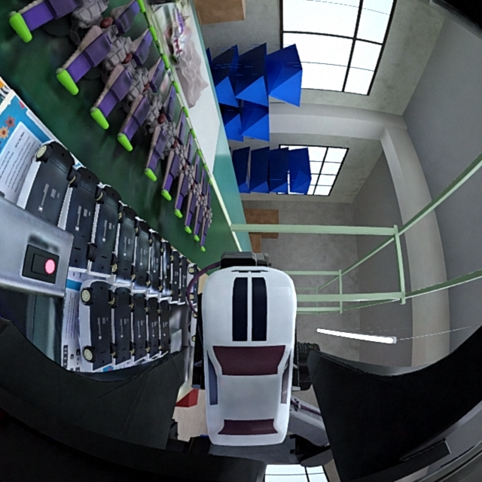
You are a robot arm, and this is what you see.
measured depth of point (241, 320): 12.4 centimetres
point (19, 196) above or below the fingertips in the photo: Above
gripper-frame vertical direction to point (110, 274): Down
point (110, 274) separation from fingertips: 26.1 centimetres
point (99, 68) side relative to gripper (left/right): Left
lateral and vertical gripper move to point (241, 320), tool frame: Left: 0.2 centimetres, up: 1.5 centimetres
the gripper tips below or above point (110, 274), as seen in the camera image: Below
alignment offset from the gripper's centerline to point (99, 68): Left: 22.1 centimetres, up: 24.0 centimetres
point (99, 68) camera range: 25.5 centimetres
